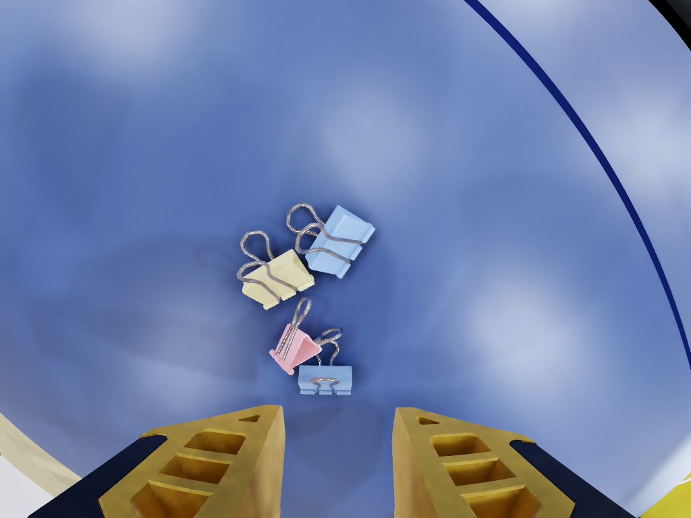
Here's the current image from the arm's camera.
To aim straight at the surface at (466, 355), how far up or down in the gripper frame should the gripper travel, in centimeters?
Answer: up 1.1 cm
Relative to the gripper, how far over to the left or right is the surface at (32, 291)?
a. left 10.6 cm b. right 10.6 cm
Answer: a
What lateral offset do the fingertips have to make up to be aligned with the surface at (466, 355)?
a. right 3.8 cm b. left 3.8 cm
Answer: a
What tool-frame translation puts the tip on the surface at (271, 54)?
a. left 1.5 cm / up 9.0 cm / forward 0.9 cm b. left 1.5 cm / down 9.0 cm / forward 0.9 cm
Answer: a
Determine if the end effector, advanced 2 cm along its pointing direction, would still be short of the surface at (32, 291).
a. No b. Yes
Answer: a
Robot, how far up or down in your own frame do you need to shift to line up with the surface at (32, 291)?
a. up 3.1 cm b. down 3.1 cm
Answer: a
